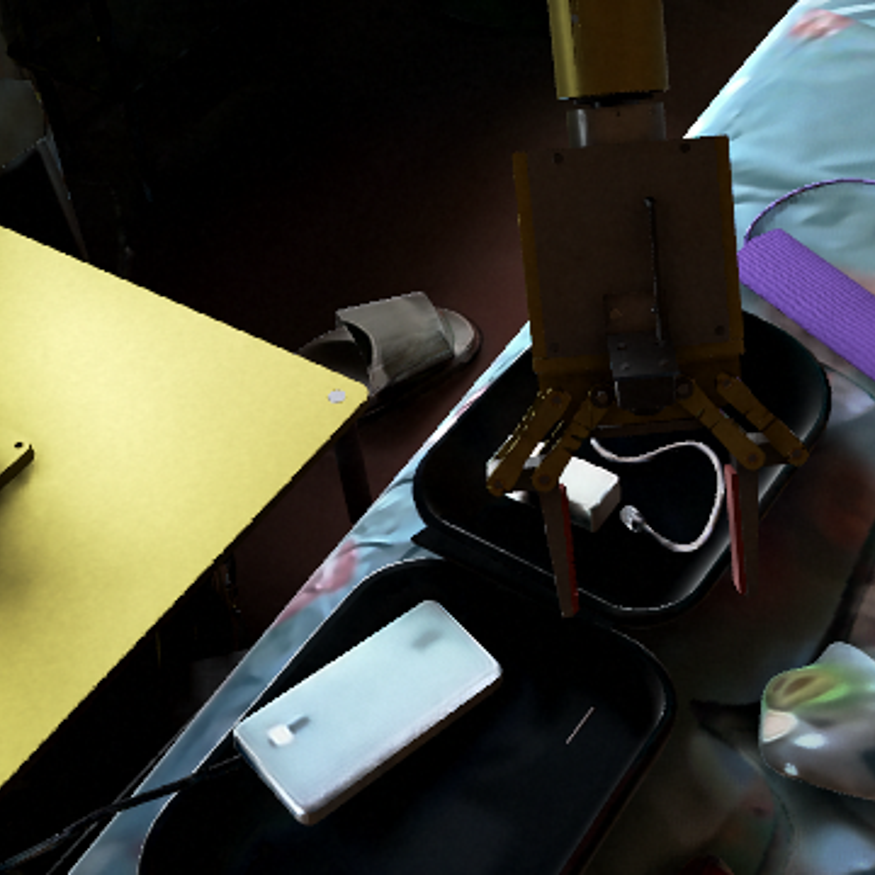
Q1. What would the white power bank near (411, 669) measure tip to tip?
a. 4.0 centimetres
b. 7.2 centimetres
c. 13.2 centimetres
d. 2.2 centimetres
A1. c. 13.2 centimetres

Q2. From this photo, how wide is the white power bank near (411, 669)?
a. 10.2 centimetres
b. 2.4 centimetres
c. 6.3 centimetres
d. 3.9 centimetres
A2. c. 6.3 centimetres

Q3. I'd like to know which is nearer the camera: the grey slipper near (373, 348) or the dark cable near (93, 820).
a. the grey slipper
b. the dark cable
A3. b. the dark cable

